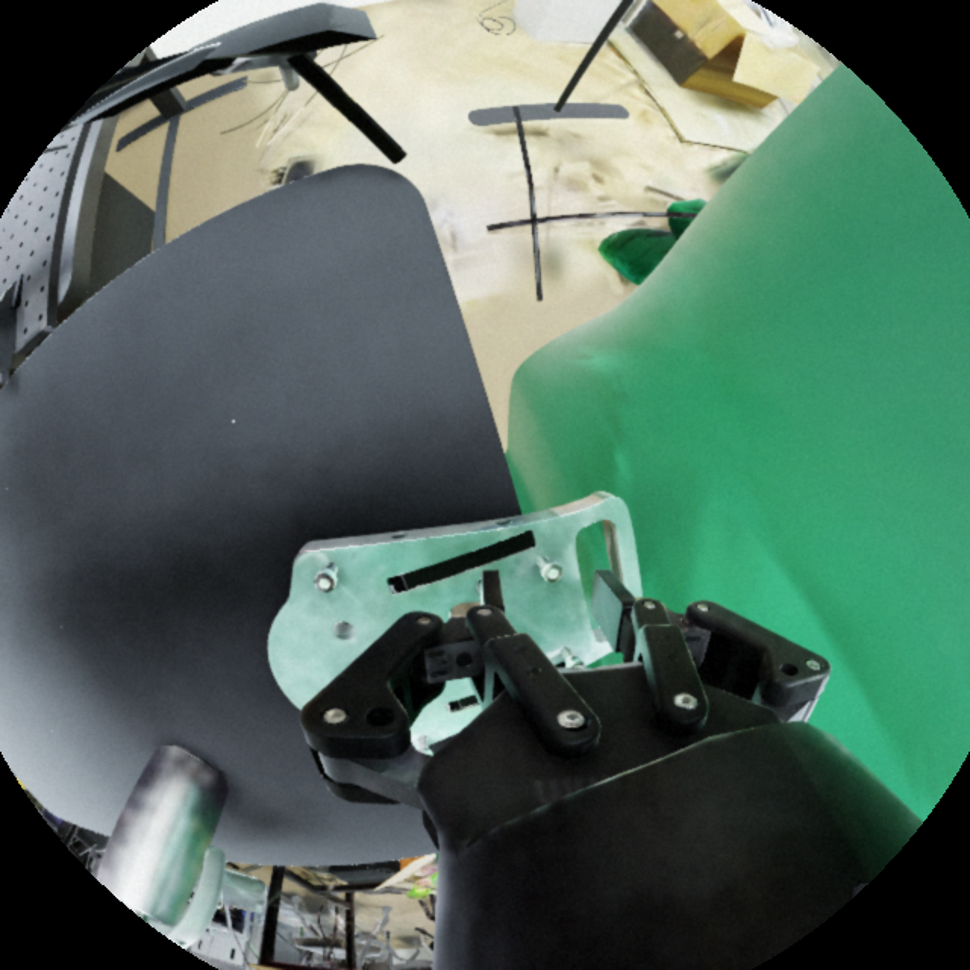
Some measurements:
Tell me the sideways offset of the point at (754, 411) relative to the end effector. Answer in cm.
20.0 cm right
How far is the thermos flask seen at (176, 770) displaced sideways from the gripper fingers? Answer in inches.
12.8 in left
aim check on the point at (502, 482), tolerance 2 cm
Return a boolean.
false
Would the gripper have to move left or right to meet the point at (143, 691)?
left
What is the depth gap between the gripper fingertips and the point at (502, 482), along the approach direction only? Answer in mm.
around 92 mm
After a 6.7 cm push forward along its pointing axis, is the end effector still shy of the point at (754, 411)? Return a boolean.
true
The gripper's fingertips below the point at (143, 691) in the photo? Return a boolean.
false
